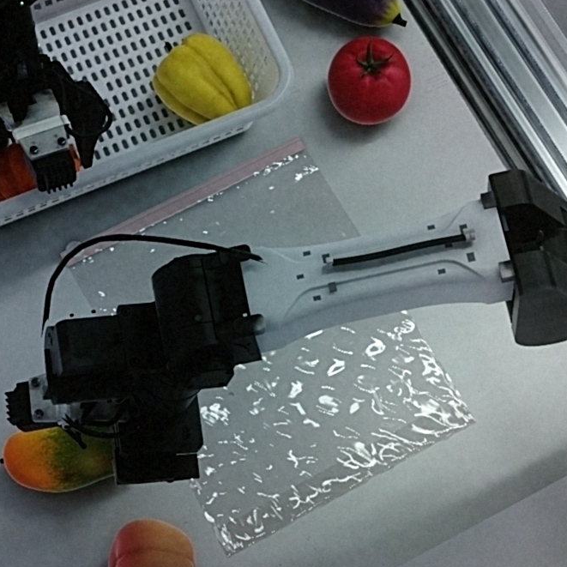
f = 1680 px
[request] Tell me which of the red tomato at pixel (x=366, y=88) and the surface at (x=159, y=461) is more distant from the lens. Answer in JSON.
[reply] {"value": "red tomato at pixel (x=366, y=88)"}
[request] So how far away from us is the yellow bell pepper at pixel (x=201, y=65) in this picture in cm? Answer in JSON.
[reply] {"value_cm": 154}
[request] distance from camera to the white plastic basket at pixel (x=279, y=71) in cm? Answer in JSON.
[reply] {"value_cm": 151}
